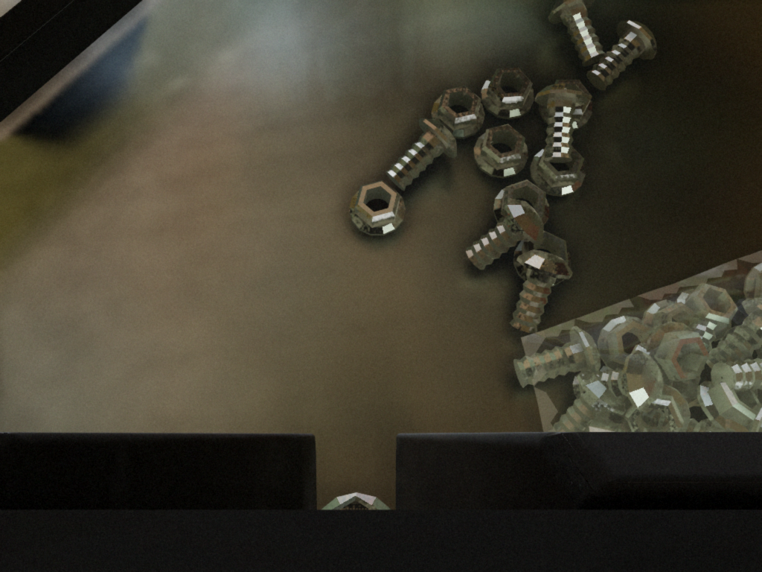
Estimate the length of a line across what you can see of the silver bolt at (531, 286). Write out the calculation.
Actual size ≈ 1.6 cm
Edge pixels: (509, 323), (552, 254)
Size in the image = √((552 - 509)² + (323 - 254)²) = 81 px
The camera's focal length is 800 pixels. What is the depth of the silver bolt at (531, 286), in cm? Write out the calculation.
Distance = focal length · actual size / size in the image = 800 · 1.6 / 81 = 15.8 cm
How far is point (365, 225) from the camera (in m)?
0.160
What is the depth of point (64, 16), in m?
0.163
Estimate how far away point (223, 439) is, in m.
0.049
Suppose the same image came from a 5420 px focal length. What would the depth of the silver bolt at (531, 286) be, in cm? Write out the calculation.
Distance = focal length · actual size / size in the image = 5420 · 1.6 / 81 = 107.1 cm
